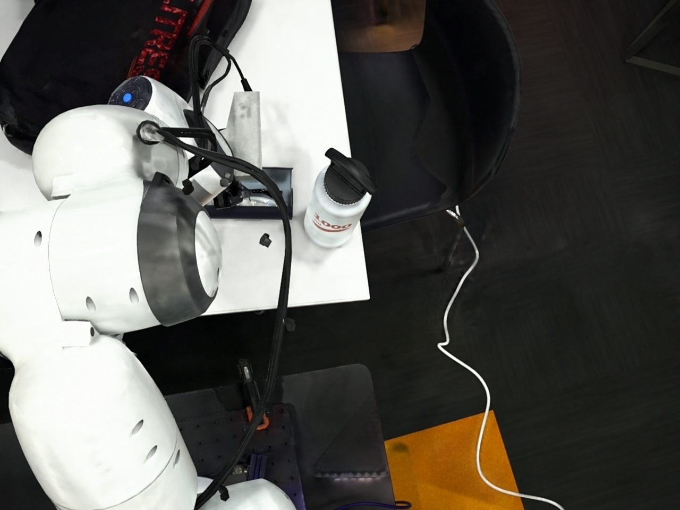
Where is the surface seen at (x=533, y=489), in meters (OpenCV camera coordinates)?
(0.530, 0.641, 1.957)

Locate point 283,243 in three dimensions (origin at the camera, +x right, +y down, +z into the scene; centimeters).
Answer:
(-10.0, -2.1, 127.9)

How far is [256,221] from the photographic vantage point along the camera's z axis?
4.204 ft

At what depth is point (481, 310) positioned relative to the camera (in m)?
2.062

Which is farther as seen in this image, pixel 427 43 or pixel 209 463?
pixel 427 43

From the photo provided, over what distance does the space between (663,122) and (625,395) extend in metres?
0.892

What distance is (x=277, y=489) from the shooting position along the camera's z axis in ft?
2.346

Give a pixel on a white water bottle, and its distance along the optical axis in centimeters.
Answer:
(325, 224), 115.8 centimeters

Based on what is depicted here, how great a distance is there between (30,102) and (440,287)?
125.6 cm

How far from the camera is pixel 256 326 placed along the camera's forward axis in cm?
196.0

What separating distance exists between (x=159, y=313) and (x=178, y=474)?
0.142 meters

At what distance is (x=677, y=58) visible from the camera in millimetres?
2372

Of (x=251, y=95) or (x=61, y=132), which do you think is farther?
(x=251, y=95)

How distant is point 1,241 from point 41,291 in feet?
0.159

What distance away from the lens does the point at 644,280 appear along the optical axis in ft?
7.079

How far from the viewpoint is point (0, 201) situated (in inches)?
48.45

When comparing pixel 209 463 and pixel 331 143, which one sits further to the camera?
pixel 331 143

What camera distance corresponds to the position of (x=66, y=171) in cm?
56.9
